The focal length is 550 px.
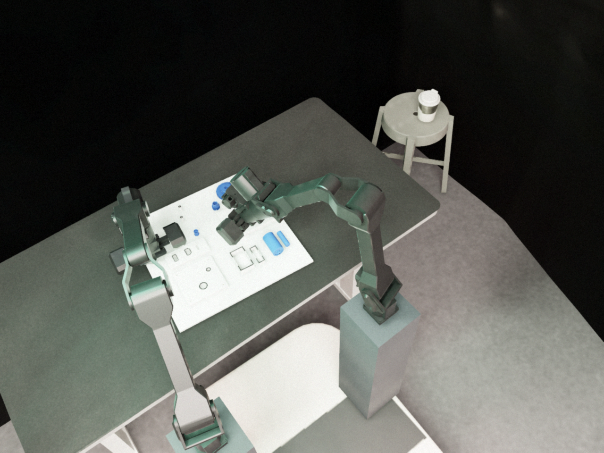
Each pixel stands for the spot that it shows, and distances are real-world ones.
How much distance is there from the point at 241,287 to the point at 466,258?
136.2 centimetres

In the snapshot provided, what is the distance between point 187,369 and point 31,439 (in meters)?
0.436

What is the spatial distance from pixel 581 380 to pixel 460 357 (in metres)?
0.453

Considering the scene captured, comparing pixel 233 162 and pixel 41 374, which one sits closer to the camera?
pixel 41 374

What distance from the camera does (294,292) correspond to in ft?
4.570

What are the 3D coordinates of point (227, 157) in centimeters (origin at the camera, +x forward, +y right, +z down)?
(168.1, -22.8, -21.2)

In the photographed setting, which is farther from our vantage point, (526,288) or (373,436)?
(526,288)

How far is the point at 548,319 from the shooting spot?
88.57 inches

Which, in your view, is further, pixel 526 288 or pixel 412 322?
pixel 526 288

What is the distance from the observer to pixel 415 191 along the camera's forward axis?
1568mm

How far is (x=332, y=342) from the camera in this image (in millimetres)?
1919

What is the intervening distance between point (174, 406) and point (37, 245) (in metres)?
0.722

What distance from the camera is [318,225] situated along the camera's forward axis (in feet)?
4.966

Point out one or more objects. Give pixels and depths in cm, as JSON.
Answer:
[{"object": "stool", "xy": [409, 133], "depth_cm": 226.2}, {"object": "large blue cylinder", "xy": [273, 247], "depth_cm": 143.3}, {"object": "lidded cup", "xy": [429, 110], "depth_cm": 223.0}]

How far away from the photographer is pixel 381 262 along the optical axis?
119.7 centimetres

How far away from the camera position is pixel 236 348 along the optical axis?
133.1cm

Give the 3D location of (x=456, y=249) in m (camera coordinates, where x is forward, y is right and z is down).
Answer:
(2.467, 0.695, 0.105)

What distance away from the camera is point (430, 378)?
6.977ft
